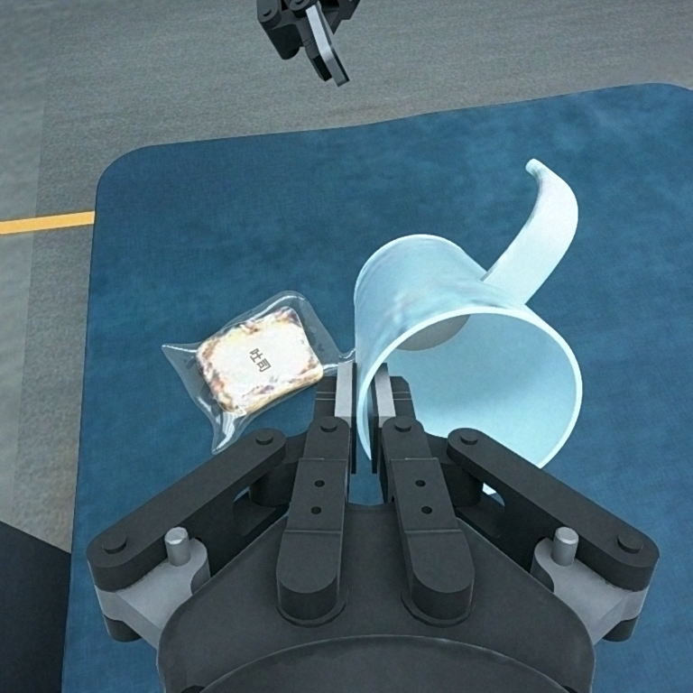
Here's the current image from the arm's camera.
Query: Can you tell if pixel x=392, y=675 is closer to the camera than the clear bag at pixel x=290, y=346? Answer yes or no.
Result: yes
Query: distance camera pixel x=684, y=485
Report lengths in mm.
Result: 439 millimeters
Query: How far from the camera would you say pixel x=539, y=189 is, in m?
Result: 0.198 meters
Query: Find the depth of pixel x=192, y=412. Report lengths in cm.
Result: 47.1 centimeters
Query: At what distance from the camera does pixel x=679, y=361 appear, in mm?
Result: 494 millimeters
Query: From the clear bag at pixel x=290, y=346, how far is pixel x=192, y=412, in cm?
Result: 9.7 centimeters
